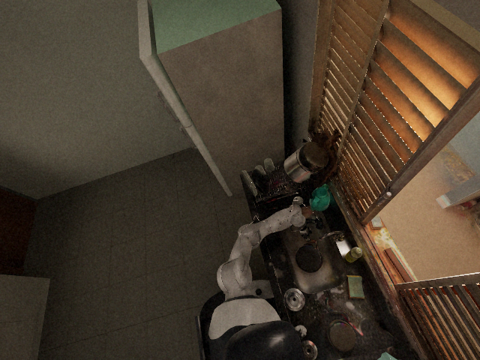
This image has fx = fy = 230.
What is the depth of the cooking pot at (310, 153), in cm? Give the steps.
Physical size ≈ 15.6 cm
Edge pixels: (299, 157), (326, 164)
Apparent size = sqrt((326 - 299)^2 + (164 - 157)^2) = 28 px
Distance from the camera = focal length * physical size / apparent size = 230 * 15.6 / 28 = 128.1 cm
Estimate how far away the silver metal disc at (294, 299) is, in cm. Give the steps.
Physical size ≈ 10.8 cm
Edge pixels: (284, 299), (304, 299)
Apparent size = 304 - 284 = 20 px
Distance from the camera = focal length * physical size / apparent size = 230 * 10.8 / 20 = 124.2 cm
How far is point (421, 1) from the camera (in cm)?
47.0
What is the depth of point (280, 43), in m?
1.156
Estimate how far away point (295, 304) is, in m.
1.260
